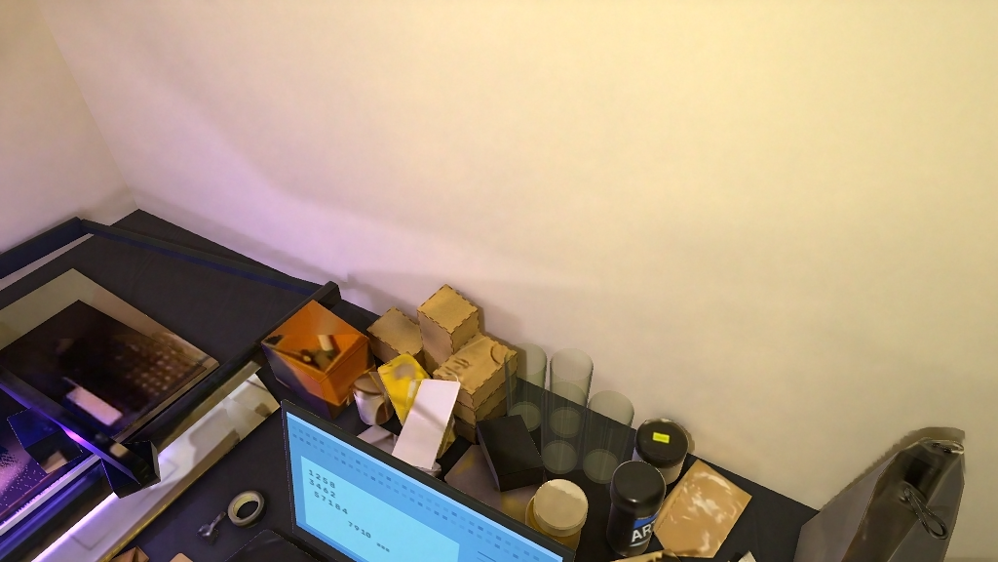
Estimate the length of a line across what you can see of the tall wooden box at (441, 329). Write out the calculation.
True size ~ 8.8 cm
Opposite edges: (420, 306), (459, 348)
Size in pixels = sqrt((459 - 420)**2 + (348 - 306)**2) = 57 px
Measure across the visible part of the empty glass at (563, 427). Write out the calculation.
True size ~ 5.6 cm
Opposite edges: (541, 427), (582, 427)
Size in pixels = 582 - 541 = 41 px
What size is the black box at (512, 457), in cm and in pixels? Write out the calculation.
True size ~ 10.4 cm
Opposite edges: (496, 417), (525, 486)
Size in pixels = sqrt((525 - 496)**2 + (486 - 417)**2) = 75 px
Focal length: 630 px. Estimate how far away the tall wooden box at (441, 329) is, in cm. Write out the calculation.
Distance = focal length * true size / size in pixels = 630 * 8.8 / 57 = 97.3 cm
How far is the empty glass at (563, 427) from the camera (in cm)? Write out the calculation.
Distance = focal length * true size / size in pixels = 630 * 5.6 / 41 = 86.0 cm
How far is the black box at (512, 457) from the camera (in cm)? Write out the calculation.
Distance = focal length * true size / size in pixels = 630 * 10.4 / 75 = 87.4 cm
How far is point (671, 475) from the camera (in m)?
0.876
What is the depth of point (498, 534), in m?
0.616
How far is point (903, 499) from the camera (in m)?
0.514
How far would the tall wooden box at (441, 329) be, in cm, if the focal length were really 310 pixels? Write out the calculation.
Distance = focal length * true size / size in pixels = 310 * 8.8 / 57 = 47.9 cm
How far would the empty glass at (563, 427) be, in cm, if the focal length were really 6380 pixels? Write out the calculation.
Distance = focal length * true size / size in pixels = 6380 * 5.6 / 41 = 871.4 cm
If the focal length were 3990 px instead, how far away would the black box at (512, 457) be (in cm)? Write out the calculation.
Distance = focal length * true size / size in pixels = 3990 * 10.4 / 75 = 553.3 cm
